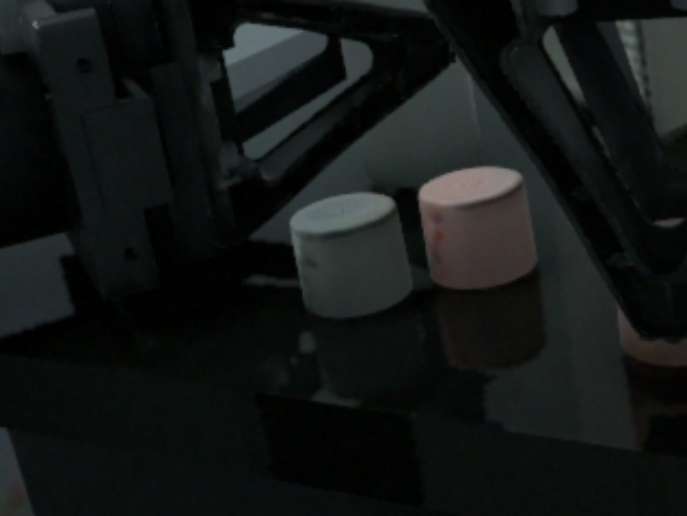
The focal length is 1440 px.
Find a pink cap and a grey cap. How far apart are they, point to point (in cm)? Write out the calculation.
Pink cap: at (474, 229), depth ≈ 30.6 cm
Grey cap: at (351, 262), depth ≈ 30.2 cm
Gap in the image plane ≈ 2.7 cm
Depth gap = 30.6 - 30.2 = 0.4 cm
Straight-line distance = sqrt(gap in the image plane^2 + depth gap^2) = sqrt(2.7^2 + 0.4^2) = 2.7 cm
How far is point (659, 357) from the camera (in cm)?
26.2
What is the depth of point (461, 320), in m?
0.298
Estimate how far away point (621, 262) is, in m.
0.250
